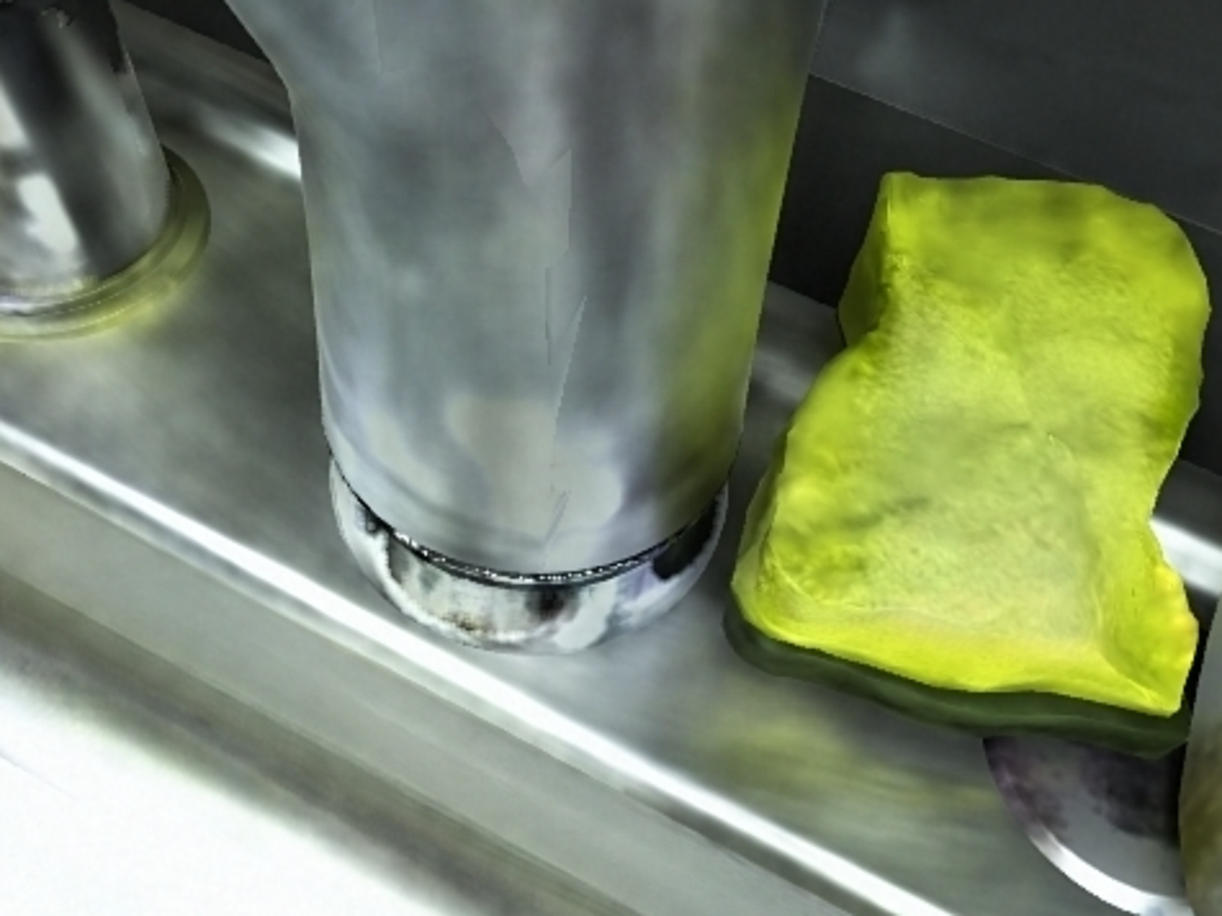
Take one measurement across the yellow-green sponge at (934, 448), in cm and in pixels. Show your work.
Actual span ~ 5.6 cm
Edges: (782, 430), (1164, 477)
Span in the image = sqrt((1164 - 782)**2 + (477 - 430)**2) = 385 px
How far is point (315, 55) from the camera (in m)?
0.070
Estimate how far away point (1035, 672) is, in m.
0.133
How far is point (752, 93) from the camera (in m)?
0.082
